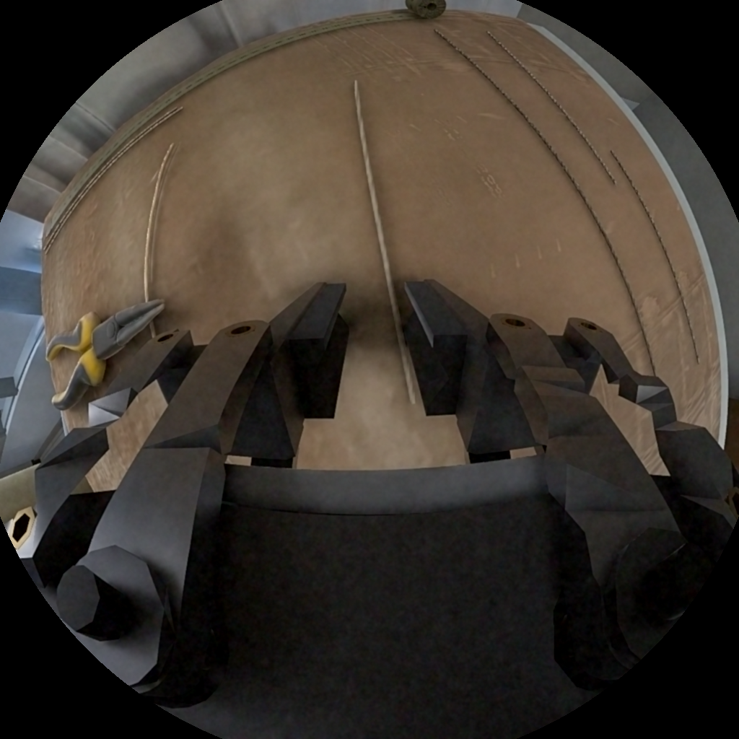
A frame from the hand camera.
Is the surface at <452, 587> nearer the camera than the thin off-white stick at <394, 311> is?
Yes.
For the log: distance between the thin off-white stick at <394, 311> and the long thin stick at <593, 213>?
The 3D distance between the thin off-white stick at <394, 311> and the long thin stick at <593, 213> comes to 139 mm.
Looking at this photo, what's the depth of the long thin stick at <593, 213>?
The camera is separated from the long thin stick at <593, 213> by 104 mm.
